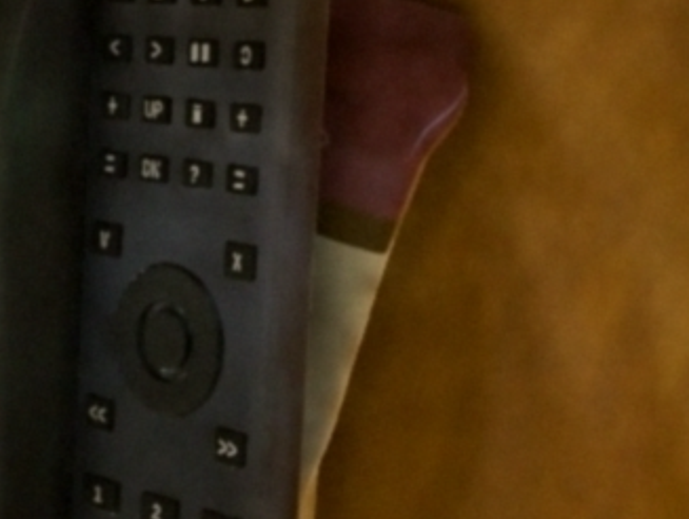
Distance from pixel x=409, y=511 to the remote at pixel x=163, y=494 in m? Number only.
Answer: 0.064
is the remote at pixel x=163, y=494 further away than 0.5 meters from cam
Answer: no
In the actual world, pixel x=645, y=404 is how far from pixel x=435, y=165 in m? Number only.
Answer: 0.060
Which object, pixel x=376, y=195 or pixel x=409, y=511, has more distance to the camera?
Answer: pixel x=409, y=511
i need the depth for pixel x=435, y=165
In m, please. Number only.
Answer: 0.254
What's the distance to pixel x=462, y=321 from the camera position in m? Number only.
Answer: 0.260
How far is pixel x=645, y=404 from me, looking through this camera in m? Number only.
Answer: 0.236
